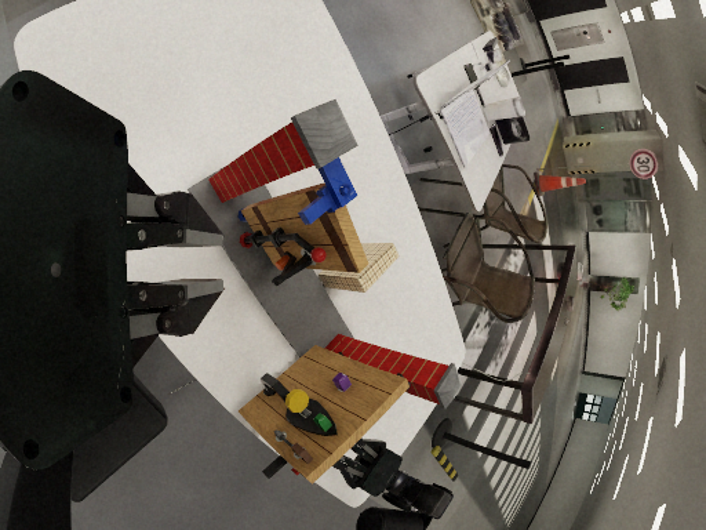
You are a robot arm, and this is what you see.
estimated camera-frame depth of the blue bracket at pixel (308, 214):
252 mm.
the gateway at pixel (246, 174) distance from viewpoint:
318 mm.
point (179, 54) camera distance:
345 mm.
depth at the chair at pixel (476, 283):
1802 mm.
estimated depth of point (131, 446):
727 mm.
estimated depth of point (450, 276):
1551 mm.
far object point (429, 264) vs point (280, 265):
Point (429, 264).
